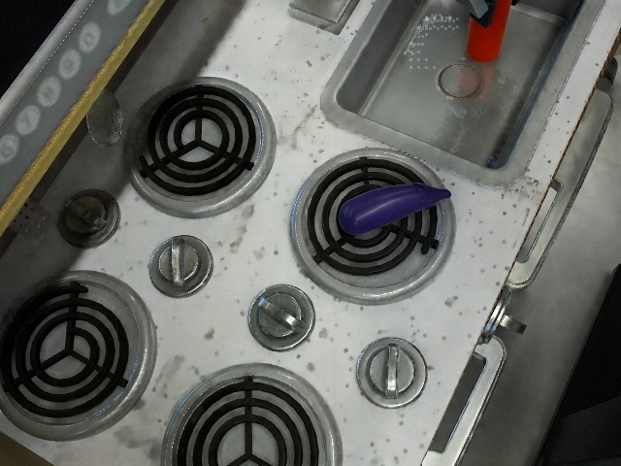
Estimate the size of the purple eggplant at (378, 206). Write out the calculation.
Real size ~ 7.6 cm
Edges: (339, 222), (432, 186)
Apparent size = sqrt((432 - 339)**2 + (222 - 186)**2) = 100 px
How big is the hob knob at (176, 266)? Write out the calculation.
Real size ~ 3.4 cm
Edges: (166, 280), (193, 246)
Apparent size = sqrt((193 - 166)**2 + (280 - 246)**2) = 43 px
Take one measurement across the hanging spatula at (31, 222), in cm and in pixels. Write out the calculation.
Real size ~ 2.5 cm
Edges: (22, 236), (42, 207)
Apparent size = sqrt((42 - 22)**2 + (236 - 207)**2) = 35 px
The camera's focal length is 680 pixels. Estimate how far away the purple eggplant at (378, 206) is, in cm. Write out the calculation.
Depth = focal length * real size / apparent size = 680 * 7.6 / 100 = 51.7 cm
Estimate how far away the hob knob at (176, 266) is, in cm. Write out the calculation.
Depth = focal length * real size / apparent size = 680 * 3.4 / 43 = 53.8 cm
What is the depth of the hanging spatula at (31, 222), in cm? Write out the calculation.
Depth = focal length * real size / apparent size = 680 * 2.5 / 35 = 48.6 cm
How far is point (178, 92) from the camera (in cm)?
59.8
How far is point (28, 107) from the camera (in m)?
0.304
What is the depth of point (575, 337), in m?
1.055
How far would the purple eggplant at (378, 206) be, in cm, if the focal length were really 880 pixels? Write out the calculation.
Depth = focal length * real size / apparent size = 880 * 7.6 / 100 = 66.9 cm
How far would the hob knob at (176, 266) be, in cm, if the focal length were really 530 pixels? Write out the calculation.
Depth = focal length * real size / apparent size = 530 * 3.4 / 43 = 41.9 cm
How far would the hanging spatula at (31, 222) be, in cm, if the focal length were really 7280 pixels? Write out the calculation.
Depth = focal length * real size / apparent size = 7280 * 2.5 / 35 = 520.0 cm
